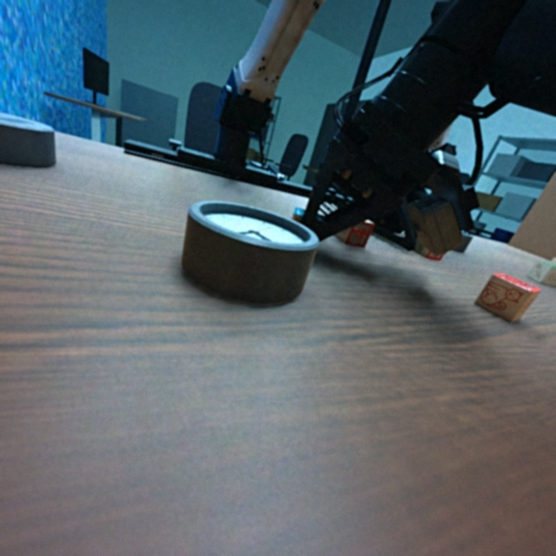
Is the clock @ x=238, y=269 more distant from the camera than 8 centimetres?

Yes.

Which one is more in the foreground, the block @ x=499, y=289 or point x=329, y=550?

Point x=329, y=550.

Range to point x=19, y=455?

Approx. 5.8 centimetres.

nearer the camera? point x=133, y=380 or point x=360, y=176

Point x=133, y=380.

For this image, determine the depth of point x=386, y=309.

Approx. 17.8 centimetres.

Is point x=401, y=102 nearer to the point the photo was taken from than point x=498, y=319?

Yes.

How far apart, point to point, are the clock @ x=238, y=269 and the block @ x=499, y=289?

Approx. 22.6 centimetres.

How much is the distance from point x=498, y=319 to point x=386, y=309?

Approx. 11.9 centimetres.

